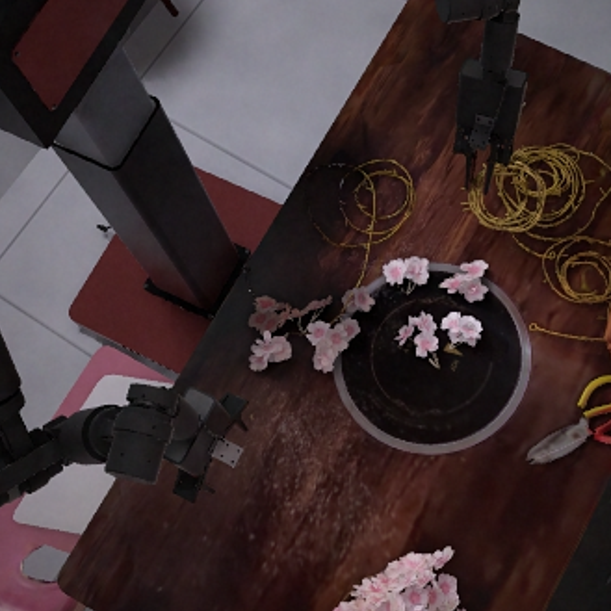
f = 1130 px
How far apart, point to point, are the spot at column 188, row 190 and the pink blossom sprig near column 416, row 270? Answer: about 0.61 meters
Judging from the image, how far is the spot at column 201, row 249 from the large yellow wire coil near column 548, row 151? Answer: about 0.85 meters
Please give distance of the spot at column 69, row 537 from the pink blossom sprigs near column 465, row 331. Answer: about 0.89 meters
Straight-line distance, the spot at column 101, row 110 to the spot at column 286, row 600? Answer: about 0.82 meters
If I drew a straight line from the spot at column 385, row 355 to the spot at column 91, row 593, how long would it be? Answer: about 0.58 meters
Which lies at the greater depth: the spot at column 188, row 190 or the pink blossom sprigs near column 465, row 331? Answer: the spot at column 188, row 190
